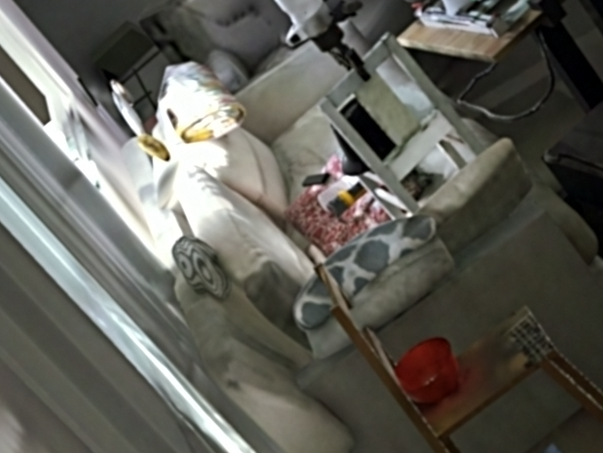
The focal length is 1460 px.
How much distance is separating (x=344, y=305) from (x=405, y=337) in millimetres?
343

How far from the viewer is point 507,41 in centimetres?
373.3

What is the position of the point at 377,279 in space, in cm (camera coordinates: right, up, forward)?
(17.6, -12.4, 340.5)

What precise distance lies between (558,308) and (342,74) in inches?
79.32

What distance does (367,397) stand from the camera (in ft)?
11.673

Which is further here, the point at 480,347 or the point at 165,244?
the point at 165,244

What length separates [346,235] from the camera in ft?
13.519

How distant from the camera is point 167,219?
14.553 ft

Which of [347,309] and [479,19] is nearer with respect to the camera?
[347,309]

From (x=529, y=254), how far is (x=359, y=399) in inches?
21.37

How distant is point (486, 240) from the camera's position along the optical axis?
3560mm

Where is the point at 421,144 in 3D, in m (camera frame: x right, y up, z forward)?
(0.309, 0.212, 3.750)

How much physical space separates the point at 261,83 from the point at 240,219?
140.8 cm

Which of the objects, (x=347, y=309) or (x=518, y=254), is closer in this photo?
(x=347, y=309)

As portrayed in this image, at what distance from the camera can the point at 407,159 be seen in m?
3.745

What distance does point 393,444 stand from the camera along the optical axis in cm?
361.3

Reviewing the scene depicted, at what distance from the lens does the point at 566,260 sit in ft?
11.683
